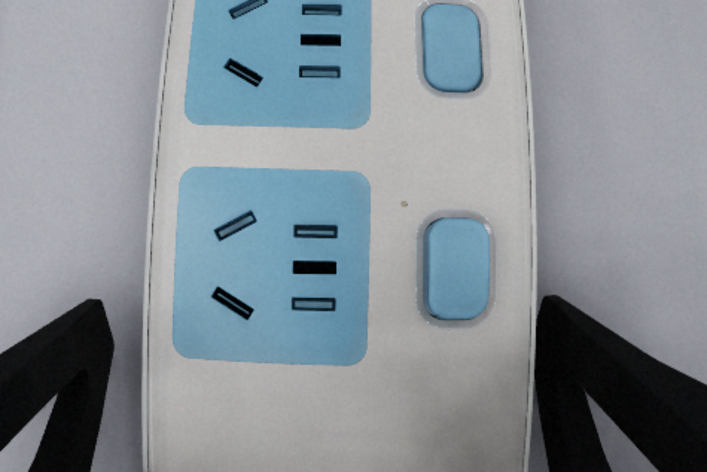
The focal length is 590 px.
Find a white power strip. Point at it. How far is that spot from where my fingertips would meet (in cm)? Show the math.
Where the fingertips would meet: at (320, 326), depth ~ 11.5 cm
White power strip: at (279, 332), depth ~ 9.9 cm
Ahead = object depth - fingertip depth = 9.9 - 11.5 = -1.6 cm
Right of the fingertips ~ -0.7 cm
Down from the fingertips ~ -0.3 cm
Straight-line distance = sqrt(ahead**2 + right**2 + down**2) = sqrt((-1.6)**2 + (-0.7)**2 + (-0.3)**2) = 1.8 cm
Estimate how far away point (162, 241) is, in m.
0.102
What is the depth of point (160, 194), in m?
0.103
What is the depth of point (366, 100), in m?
0.107
